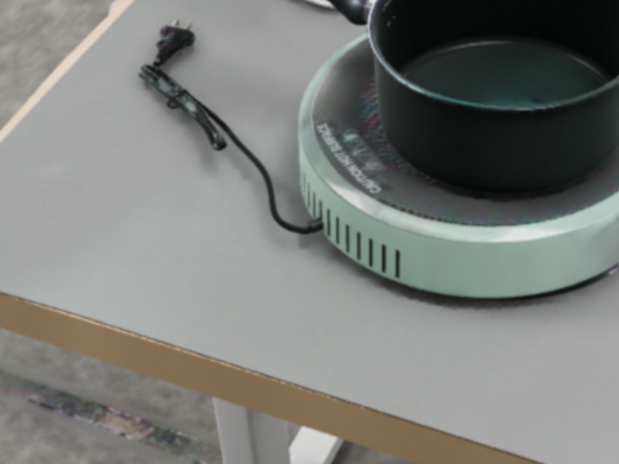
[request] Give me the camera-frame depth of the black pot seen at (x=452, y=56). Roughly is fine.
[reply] 106 centimeters
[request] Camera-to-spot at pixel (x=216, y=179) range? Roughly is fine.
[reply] 108 centimeters
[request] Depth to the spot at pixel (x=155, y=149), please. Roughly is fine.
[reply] 111 centimeters
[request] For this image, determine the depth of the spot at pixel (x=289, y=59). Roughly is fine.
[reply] 119 centimeters
